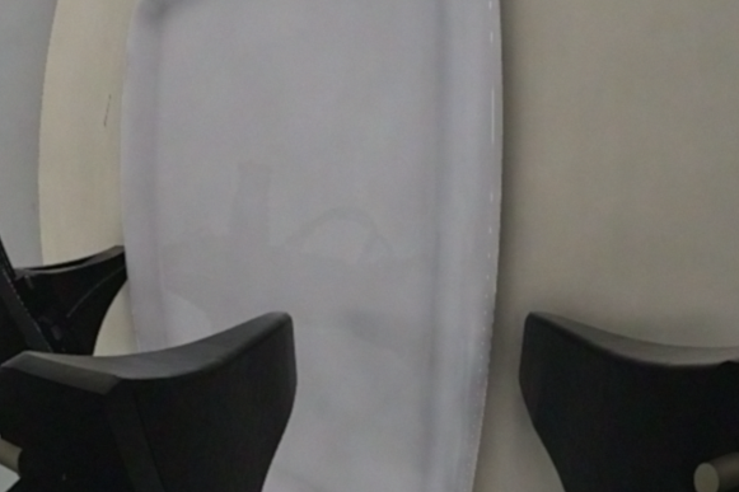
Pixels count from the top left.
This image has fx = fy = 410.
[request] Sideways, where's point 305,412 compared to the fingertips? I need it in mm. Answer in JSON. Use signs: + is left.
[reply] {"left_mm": 37}
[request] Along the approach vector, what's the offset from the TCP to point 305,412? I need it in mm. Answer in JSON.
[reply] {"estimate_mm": 37}
